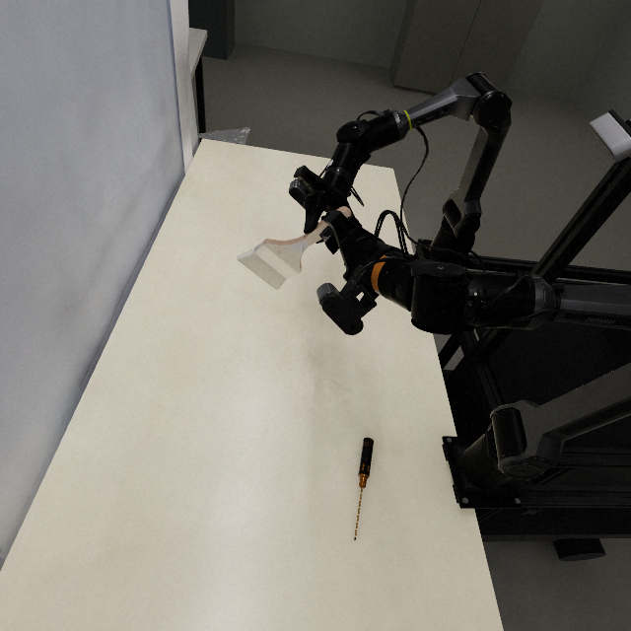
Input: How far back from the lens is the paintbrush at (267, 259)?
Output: Approx. 727 millimetres
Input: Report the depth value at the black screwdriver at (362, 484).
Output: Approx. 640 millimetres
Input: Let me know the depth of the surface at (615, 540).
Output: Approx. 1408 millimetres
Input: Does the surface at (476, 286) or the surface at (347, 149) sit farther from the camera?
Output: The surface at (347, 149)
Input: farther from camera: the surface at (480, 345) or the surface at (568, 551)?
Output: The surface at (568, 551)
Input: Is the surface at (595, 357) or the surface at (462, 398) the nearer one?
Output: The surface at (595, 357)
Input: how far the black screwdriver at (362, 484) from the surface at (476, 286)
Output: Approx. 411 millimetres
